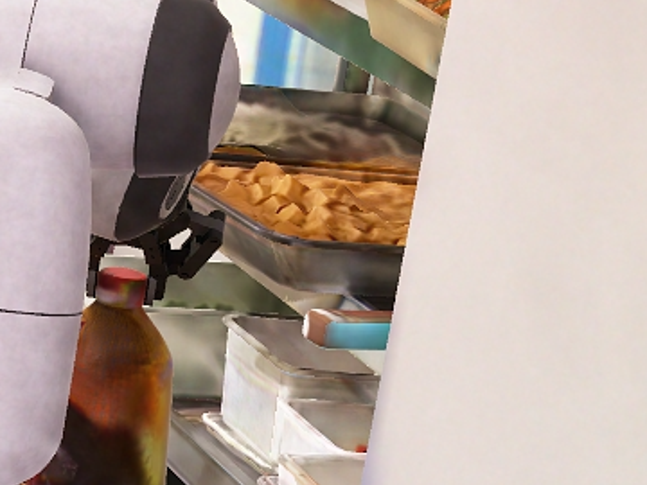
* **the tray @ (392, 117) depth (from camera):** 3.5 m
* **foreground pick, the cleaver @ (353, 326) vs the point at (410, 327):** the point at (410, 327)
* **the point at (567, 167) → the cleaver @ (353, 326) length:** 1.3 m
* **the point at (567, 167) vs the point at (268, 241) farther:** the point at (268, 241)
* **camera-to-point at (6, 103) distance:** 1.8 m
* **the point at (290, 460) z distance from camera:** 2.9 m
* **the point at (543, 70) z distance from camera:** 1.5 m
